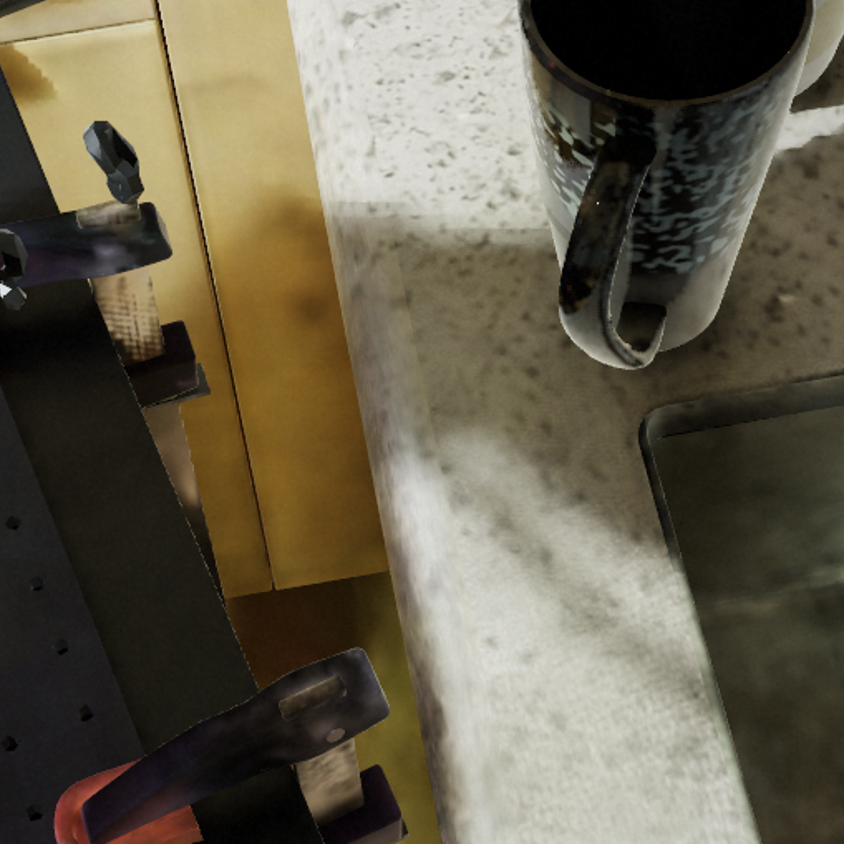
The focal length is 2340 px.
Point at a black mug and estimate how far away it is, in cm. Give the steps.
Location: (657, 113)
Endpoints: (524, 86), (767, 167)
Size in the image = sqrt((767 - 524)^2 + (167 - 86)^2) = 256 px
True size ≈ 8.1 cm
Distance = focal length * true size / size in the image = 2340 * 8.1 / 256 = 74.0 cm
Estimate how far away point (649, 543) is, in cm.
77.8
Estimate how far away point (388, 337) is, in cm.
83.5
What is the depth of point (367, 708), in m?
0.720
